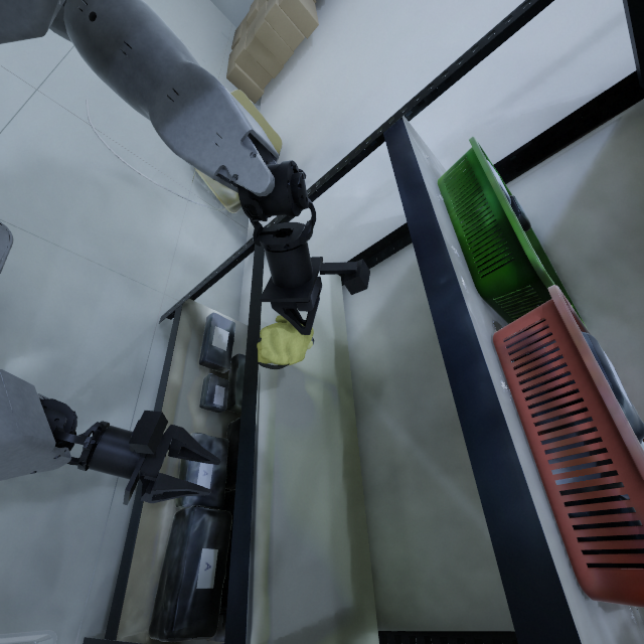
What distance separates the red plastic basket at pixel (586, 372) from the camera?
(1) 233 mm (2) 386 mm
2
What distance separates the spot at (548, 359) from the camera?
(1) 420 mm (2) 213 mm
1
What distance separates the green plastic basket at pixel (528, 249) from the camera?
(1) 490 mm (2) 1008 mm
1
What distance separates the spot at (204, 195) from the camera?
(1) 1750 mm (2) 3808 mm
1
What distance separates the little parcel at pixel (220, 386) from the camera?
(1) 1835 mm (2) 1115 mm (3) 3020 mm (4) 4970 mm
2
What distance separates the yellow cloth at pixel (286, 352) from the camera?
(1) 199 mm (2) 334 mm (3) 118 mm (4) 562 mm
4
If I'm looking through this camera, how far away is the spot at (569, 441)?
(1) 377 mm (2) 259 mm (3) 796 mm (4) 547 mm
1
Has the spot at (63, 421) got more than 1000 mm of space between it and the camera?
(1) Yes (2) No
2
